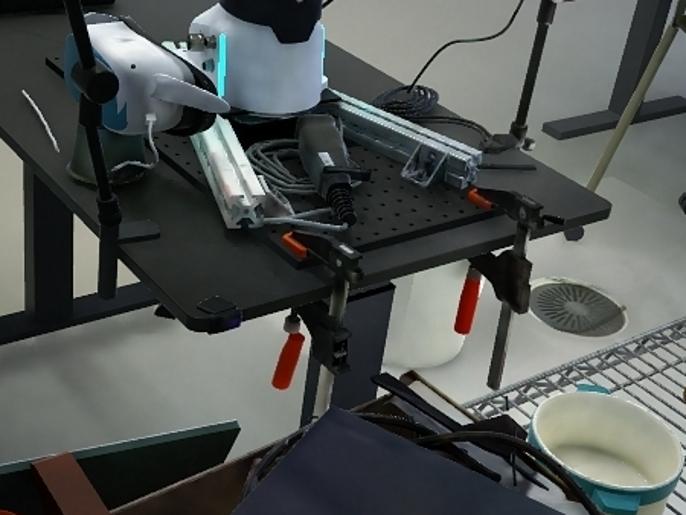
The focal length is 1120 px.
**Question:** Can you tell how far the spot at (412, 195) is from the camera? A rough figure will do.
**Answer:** It's about 1.3 m away.

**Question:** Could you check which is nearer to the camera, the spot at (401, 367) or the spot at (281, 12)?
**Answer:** The spot at (281, 12), by the look of it.

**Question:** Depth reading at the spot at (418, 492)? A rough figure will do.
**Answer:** Depth: 0.5 m.

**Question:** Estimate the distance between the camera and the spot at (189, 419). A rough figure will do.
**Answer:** 2.1 m from the camera.

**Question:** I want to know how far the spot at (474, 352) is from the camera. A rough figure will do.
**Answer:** About 2.4 m.

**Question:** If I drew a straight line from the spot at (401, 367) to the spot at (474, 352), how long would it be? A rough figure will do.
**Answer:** They're about 0.2 m apart.

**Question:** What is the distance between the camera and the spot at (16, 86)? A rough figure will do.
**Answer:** I'd say 1.5 m.

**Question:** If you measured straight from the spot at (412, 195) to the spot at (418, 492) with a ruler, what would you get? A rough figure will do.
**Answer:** Looks like 0.8 m.

